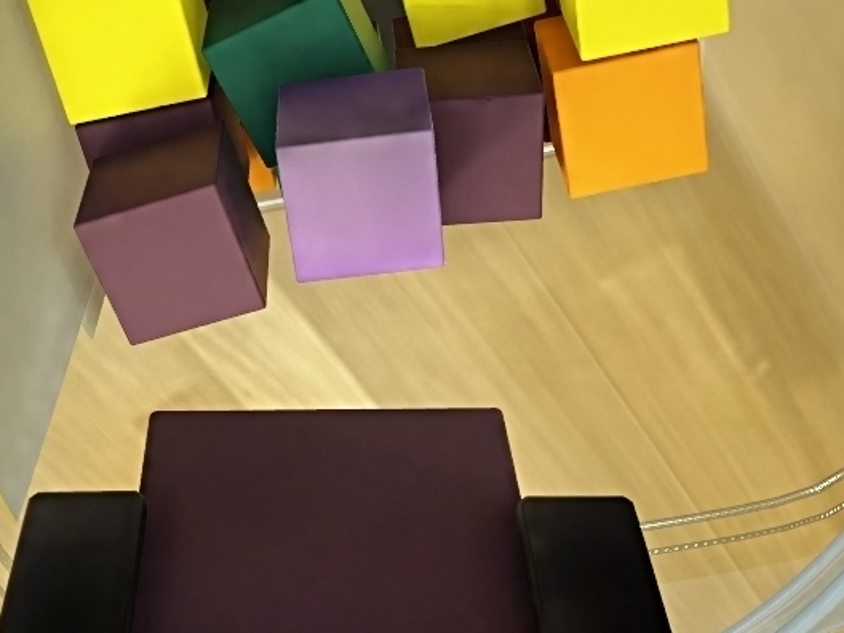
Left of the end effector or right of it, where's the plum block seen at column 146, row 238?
Easy: left.
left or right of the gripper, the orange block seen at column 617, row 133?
Hmm, right.
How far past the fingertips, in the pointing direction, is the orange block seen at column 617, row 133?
Still 15.7cm.
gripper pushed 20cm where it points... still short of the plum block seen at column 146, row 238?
Nope
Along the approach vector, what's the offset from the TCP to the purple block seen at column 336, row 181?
13.1cm ahead.
